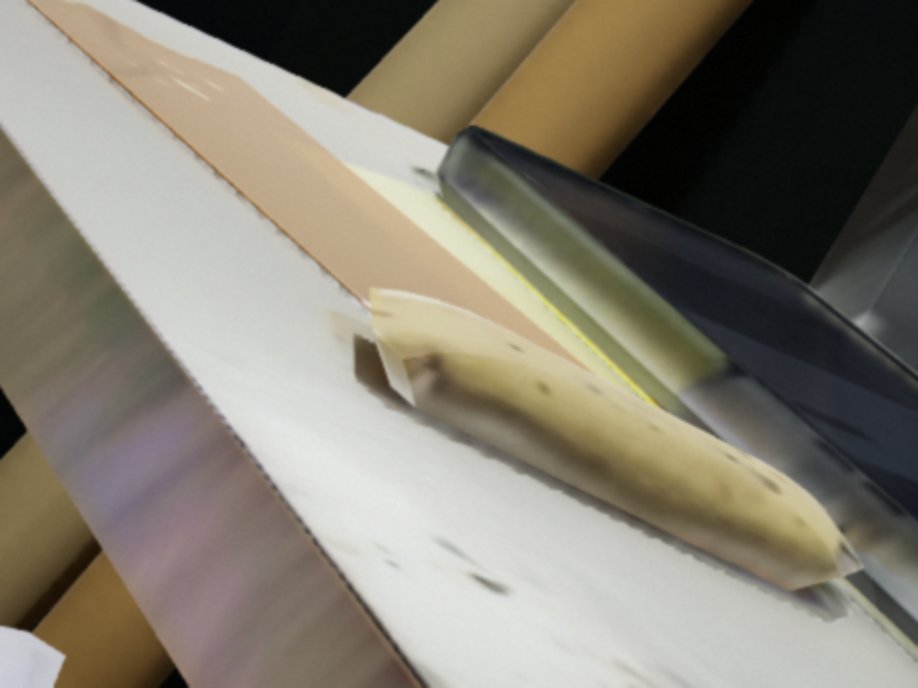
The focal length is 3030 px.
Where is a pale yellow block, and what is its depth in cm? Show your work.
Location: (621, 469)
Edges: (371, 323), (861, 568)
Size in pixels = √((861 - 371)² + (568 - 323)²) = 548 px
Actual size ≈ 6.8 cm
Distance from the camera = focal length · actual size / size in pixels = 3030 · 6.8 / 548 = 37.6 cm
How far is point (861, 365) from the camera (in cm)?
47.9
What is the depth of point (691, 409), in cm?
41.6
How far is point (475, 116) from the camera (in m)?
1.961
